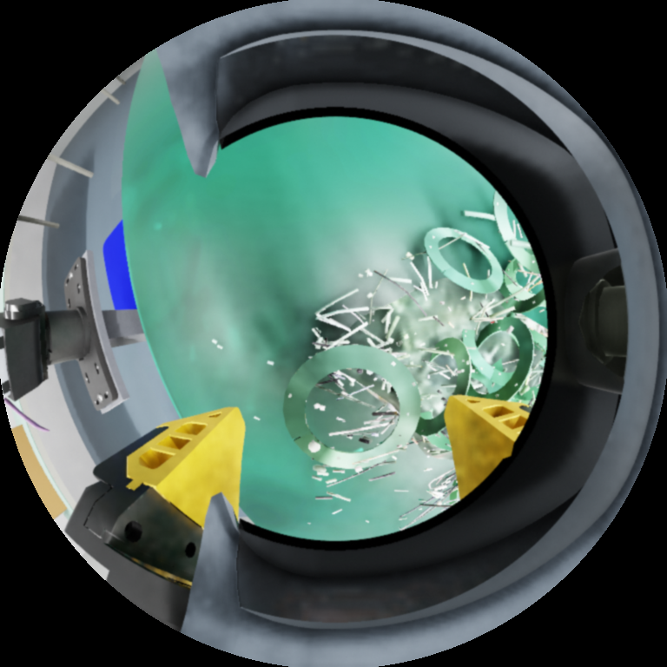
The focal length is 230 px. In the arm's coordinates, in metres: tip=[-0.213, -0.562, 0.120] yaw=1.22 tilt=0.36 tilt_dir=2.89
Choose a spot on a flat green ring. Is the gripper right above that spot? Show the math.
Flat green ring: at (309, 377)
Spot straight below the gripper: (344, 368)
Gap right in the image ~ -0.016 m
Gap up in the image ~ 0.015 m (measured in the arm's xy plane; from this camera angle, the point appears below the landing spot)
Image right, in the arm's axes = (cos(yaw), sin(yaw)) = (cos(1.22), sin(1.22)) = (0.344, 0.939)
Image up, in the arm's axes = (-sin(yaw), cos(yaw)) = (-0.939, 0.344)
Move = gap right * image right + gap up * image up = -0.016 * (0.344, 0.939) + 0.015 * (-0.939, 0.344) = (-0.020, -0.010) m
Target = tip + move = (-0.213, -0.562) + (-0.020, -0.010) = (-0.233, -0.572) m
Distance to move = sqrt((-0.020)**2 + (-0.010)**2) = 0.022 m
Lined up (within 0.02 m)? 0.022 >= 0.02, so no
